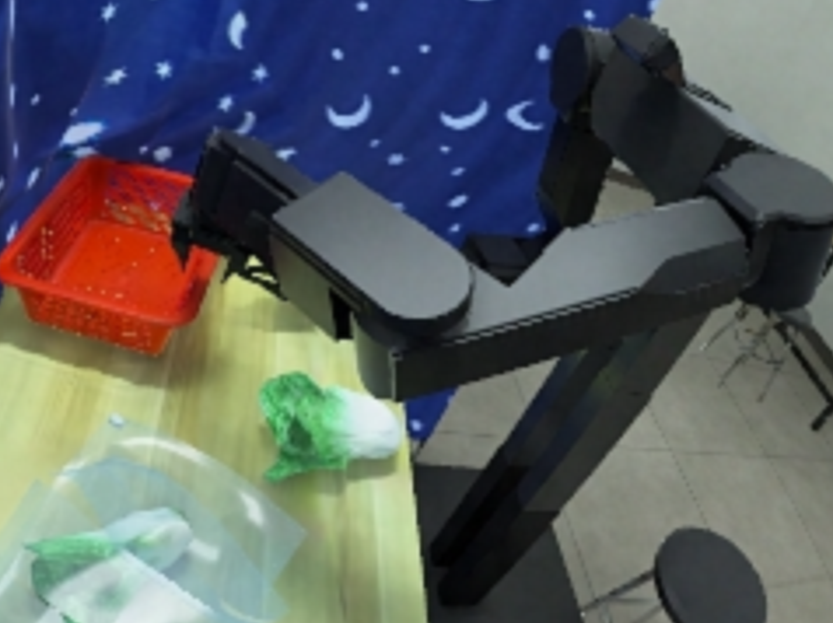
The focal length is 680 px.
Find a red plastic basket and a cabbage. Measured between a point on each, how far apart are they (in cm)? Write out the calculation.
Red plastic basket: at (110, 309), depth ~ 77.6 cm
Cabbage: at (316, 418), depth ~ 77.1 cm
Gap in the image plane ~ 27.8 cm
Depth gap = 77.6 - 77.1 = 0.5 cm
Total distance = sqrt(gap in the image plane**2 + depth gap**2) = sqrt(27.8**2 + 0.5**2) = 27.8 cm
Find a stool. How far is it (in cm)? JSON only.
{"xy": [722, 600], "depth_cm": 117.1}
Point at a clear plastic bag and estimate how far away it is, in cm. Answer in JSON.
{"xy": [225, 572], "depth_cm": 64.5}
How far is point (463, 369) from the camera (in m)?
0.491
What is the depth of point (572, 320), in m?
0.477
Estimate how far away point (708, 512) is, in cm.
204.9
